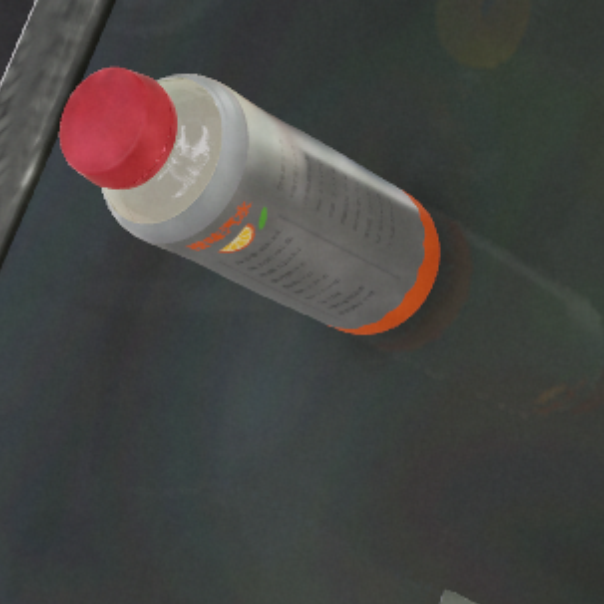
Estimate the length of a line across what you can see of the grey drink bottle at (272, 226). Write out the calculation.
True size ≈ 5.8 cm
Opposite edges: (243, 285), (316, 139)
Size in the image = √((316 − 243)² + (285 − 139)²) = 163 px
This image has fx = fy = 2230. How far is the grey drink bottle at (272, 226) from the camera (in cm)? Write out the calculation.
Distance = focal length × true size / size in the image = 2230 × 5.8 / 163 = 79.3 cm
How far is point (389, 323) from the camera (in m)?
0.851
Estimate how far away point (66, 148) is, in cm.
73.6
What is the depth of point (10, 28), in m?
1.522
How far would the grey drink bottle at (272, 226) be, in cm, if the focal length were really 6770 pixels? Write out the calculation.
Distance = focal length × true size / size in the image = 6770 × 5.8 / 163 = 240.9 cm
